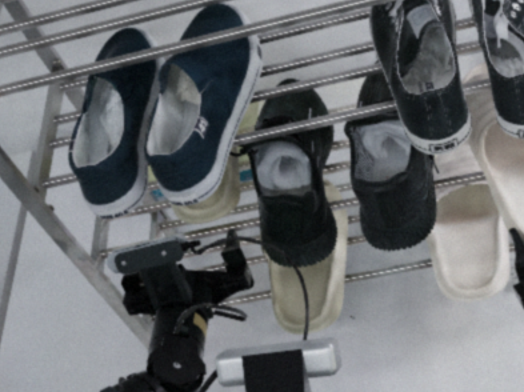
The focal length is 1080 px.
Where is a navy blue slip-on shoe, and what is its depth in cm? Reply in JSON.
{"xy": [182, 135], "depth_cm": 117.1}
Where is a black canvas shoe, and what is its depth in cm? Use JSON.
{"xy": [443, 123], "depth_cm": 104.5}
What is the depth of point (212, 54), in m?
1.174
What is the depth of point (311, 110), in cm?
130.9
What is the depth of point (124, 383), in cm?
103.5
